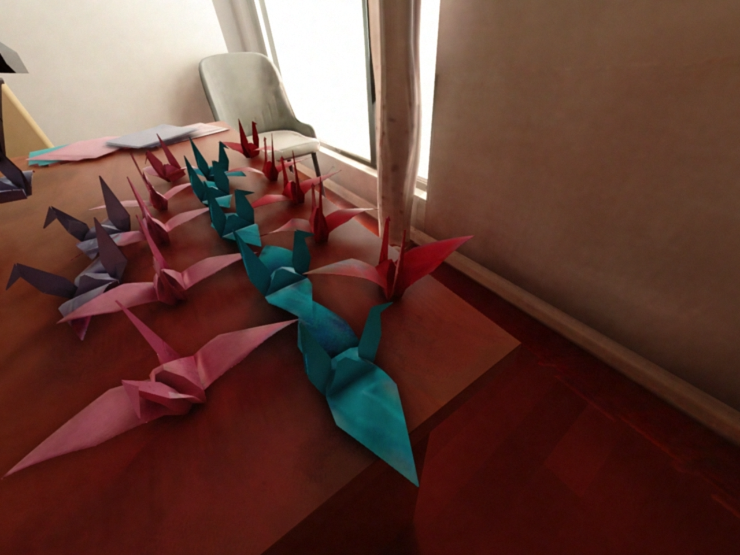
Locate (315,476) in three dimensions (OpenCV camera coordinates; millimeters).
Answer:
(-25, 89, 122)

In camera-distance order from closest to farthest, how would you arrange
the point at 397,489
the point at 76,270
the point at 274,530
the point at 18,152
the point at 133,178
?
the point at 274,530, the point at 76,270, the point at 397,489, the point at 133,178, the point at 18,152

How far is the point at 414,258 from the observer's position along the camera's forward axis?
0.20 m

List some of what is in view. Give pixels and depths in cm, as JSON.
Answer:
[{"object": "pink origami crane", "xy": [177, 285], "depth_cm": 20.7}, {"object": "red origami crane", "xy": [339, 217], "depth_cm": 26.3}, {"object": "teal origami crane", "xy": [277, 284], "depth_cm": 20.0}]

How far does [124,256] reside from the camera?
0.22 m

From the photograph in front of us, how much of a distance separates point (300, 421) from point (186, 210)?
12.98 inches

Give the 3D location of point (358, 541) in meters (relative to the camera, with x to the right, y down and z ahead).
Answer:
(-0.017, 0.383, 0.394)

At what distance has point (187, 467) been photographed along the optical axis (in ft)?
0.42

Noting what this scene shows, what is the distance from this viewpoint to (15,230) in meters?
0.34

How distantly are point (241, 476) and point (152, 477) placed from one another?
42 mm

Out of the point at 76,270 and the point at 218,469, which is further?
the point at 76,270

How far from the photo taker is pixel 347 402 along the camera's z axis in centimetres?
12.9

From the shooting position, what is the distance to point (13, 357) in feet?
0.61

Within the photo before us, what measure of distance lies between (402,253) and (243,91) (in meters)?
1.93

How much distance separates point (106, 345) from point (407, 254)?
0.729 feet

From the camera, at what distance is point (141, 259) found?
269mm

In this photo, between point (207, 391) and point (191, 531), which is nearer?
point (191, 531)

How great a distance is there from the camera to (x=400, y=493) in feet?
1.26
